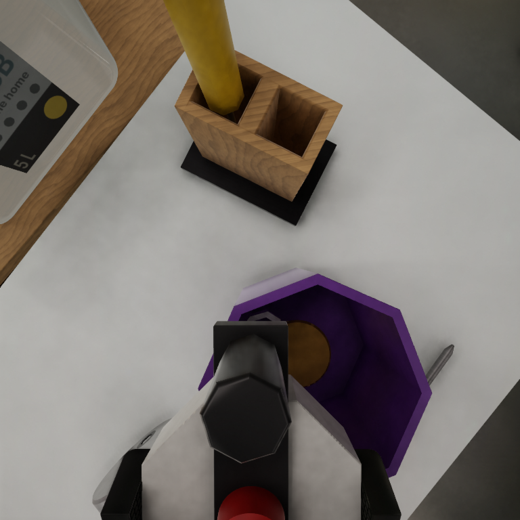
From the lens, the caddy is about 0.165 metres away.
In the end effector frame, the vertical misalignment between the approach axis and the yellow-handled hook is 0.120 metres up.
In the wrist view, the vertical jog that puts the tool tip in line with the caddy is 0.098 metres up.
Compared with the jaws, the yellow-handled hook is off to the left.
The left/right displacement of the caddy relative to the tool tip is 0.007 metres to the right.
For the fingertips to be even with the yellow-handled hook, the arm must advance 0.057 metres.
